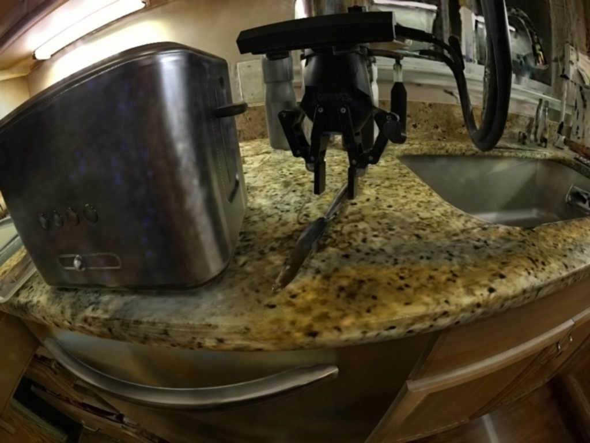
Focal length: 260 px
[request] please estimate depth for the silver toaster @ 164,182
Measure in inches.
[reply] Roughly 6 inches.
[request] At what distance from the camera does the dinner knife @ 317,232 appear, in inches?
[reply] Roughly 11 inches.
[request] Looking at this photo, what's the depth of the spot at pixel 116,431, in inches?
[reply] Roughly 18 inches.
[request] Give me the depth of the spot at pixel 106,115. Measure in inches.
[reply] Roughly 5 inches.
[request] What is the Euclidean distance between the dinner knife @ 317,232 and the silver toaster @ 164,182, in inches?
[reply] Roughly 7 inches.
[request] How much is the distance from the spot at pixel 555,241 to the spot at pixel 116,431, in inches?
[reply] Roughly 42 inches.
